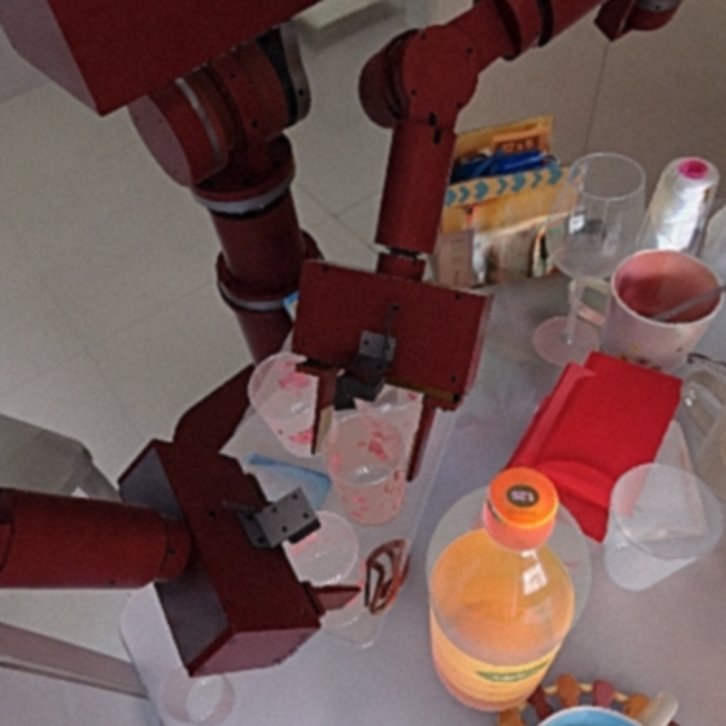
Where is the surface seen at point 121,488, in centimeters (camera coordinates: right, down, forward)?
(-15.4, 8.3, 41.9)

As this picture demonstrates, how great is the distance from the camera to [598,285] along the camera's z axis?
634mm

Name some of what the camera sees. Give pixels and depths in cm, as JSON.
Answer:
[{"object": "orange juice bottle", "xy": [492, 650], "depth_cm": 32.5}, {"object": "clear plastic cup", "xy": [684, 529], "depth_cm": 48.4}, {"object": "clear wine glass", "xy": [577, 242], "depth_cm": 54.0}, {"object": "red patterned cup", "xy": [369, 471], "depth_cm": 59.9}]

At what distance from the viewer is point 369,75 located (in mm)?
522

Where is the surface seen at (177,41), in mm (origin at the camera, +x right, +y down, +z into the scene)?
(-147, -253, 550)

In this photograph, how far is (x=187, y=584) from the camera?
1.185 ft

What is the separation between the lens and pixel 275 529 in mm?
417

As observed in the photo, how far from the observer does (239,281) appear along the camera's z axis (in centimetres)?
83.6

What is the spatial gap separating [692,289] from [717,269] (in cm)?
9.8

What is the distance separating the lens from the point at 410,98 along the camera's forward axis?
1.531 feet

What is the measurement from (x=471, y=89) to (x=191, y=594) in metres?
0.382

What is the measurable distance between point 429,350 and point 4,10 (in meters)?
0.448

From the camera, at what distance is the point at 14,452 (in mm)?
1078

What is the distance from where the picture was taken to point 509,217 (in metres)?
0.675
